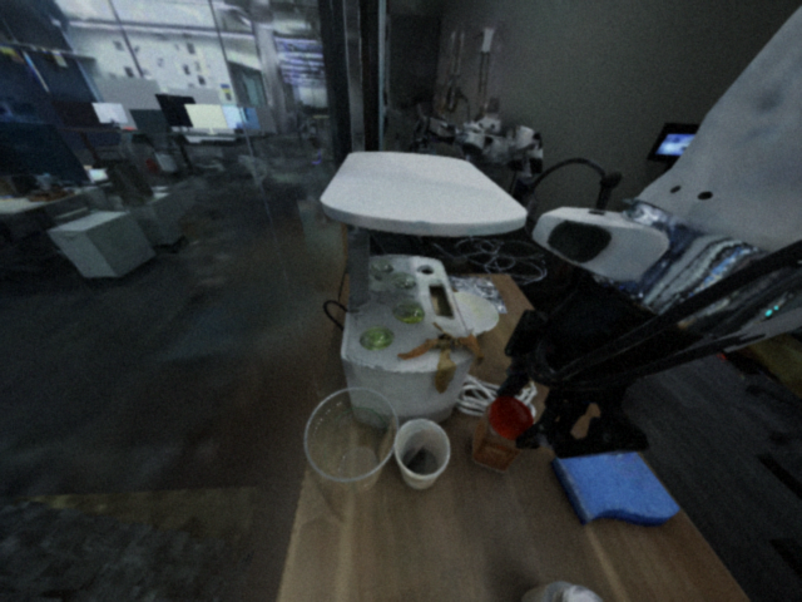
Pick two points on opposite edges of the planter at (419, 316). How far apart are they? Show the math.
Physical size ≈ 14.9 cm
Edges: (351, 308), (462, 322)
Size in pixels = sqrt((462 - 351)^2 + (322 - 308)^2) = 112 px
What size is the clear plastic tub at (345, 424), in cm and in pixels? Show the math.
Physical size ≈ 9.3 cm
Edges: (312, 411), (389, 457)
Size in pixels = sqrt((389 - 312)^2 + (457 - 411)^2) = 90 px
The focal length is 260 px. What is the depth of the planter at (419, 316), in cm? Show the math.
Depth = focal length * physical size / size in pixels = 260 * 14.9 / 112 = 34.6 cm
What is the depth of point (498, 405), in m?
0.28
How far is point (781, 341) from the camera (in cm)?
15.6
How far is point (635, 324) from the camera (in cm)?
15.8
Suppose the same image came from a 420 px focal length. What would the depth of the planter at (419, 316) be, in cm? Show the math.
Depth = focal length * physical size / size in pixels = 420 * 14.9 / 112 = 55.9 cm
